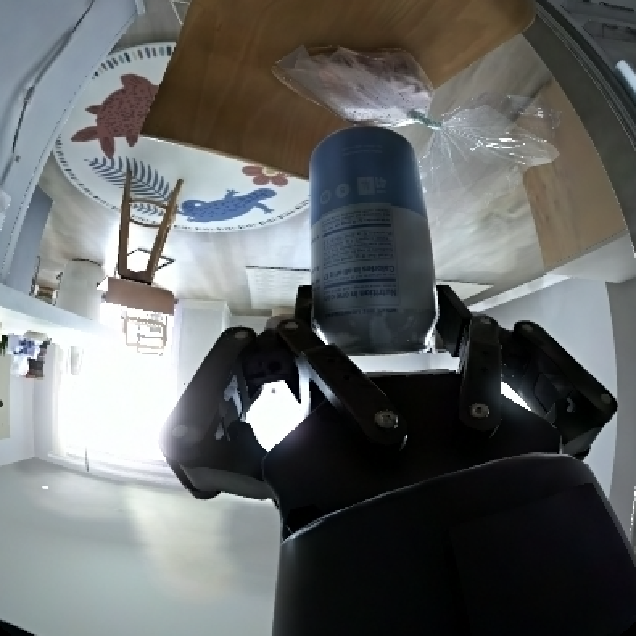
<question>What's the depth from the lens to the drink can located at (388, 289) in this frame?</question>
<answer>about 13.2 centimetres</answer>
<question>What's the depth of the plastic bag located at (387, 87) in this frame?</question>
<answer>about 28.8 centimetres</answer>
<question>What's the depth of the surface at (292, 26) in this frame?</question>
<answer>about 26.7 centimetres</answer>
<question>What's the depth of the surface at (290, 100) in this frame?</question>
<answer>about 37.9 centimetres</answer>
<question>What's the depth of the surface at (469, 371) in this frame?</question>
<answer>about 8.7 centimetres</answer>
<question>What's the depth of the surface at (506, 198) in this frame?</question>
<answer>about 159.6 centimetres</answer>
